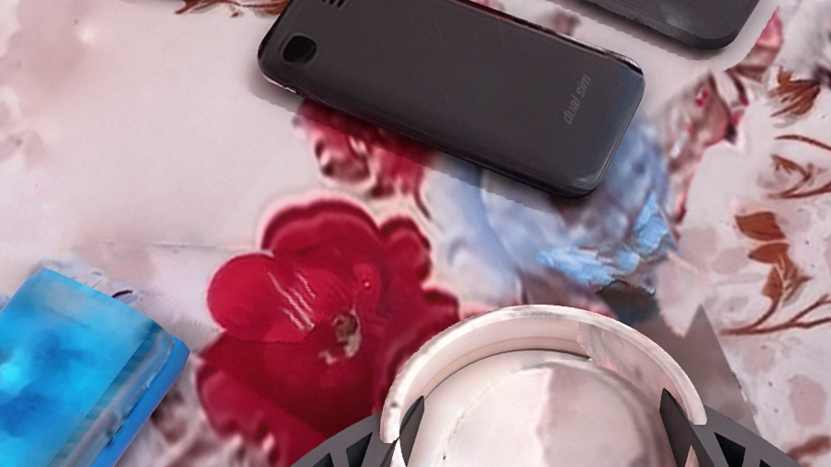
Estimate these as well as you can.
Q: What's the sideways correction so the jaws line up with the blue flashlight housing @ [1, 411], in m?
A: Left 0.117 m
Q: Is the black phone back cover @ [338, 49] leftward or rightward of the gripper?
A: Left
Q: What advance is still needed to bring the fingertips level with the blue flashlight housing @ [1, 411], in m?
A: 0.006 m
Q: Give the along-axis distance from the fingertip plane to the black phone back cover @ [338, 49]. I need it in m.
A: 0.109 m
